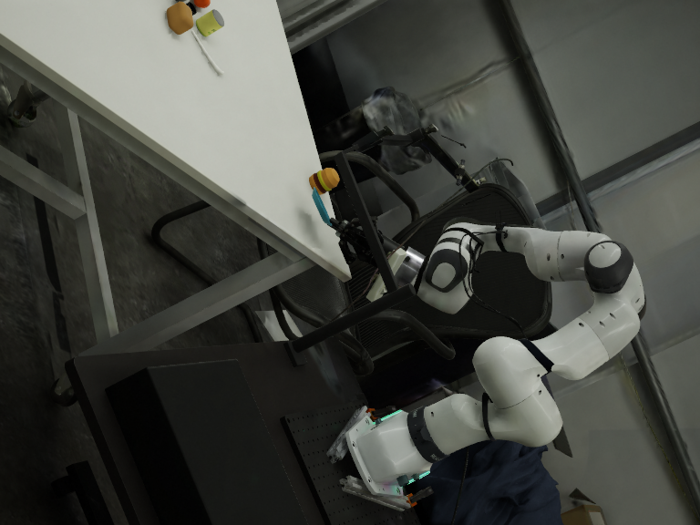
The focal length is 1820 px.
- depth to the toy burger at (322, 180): 4.22 metres
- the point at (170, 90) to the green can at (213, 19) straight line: 0.34 metres
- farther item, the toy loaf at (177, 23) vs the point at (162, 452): The toy loaf at (177, 23)
